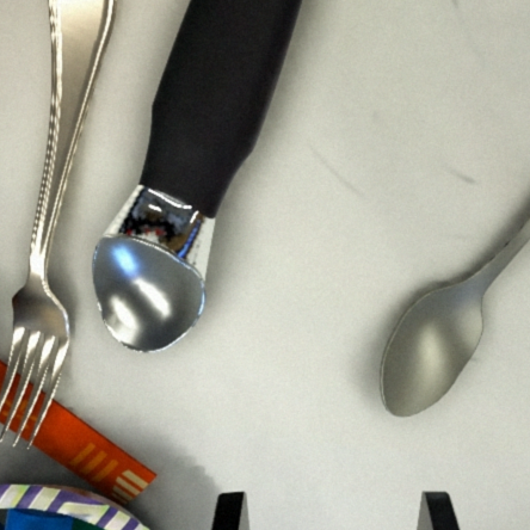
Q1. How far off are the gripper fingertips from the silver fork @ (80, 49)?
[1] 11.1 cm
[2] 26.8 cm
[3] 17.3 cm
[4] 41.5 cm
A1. 3

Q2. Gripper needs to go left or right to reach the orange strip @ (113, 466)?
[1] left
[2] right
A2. 1

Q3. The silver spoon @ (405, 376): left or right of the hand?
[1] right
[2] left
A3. 1

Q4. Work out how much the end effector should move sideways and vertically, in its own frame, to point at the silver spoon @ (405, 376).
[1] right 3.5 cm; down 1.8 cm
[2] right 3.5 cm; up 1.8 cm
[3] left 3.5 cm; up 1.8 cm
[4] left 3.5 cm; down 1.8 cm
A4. 1

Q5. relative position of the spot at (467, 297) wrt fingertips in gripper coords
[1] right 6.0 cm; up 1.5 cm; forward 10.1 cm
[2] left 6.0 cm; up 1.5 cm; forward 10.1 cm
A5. 1

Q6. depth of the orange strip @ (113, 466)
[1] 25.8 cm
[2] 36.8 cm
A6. 1

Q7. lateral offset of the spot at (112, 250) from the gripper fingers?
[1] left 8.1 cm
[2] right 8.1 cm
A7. 1

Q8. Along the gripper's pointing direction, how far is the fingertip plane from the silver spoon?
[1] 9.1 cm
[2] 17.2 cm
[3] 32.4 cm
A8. 1

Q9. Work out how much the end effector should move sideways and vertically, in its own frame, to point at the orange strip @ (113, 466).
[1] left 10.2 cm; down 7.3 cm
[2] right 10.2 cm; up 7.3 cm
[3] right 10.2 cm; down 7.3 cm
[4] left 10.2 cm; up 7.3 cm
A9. 1

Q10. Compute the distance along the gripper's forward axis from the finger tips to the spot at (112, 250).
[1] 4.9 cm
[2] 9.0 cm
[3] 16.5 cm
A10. 2

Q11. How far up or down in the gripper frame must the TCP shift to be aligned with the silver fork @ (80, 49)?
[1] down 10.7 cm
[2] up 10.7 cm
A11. 2

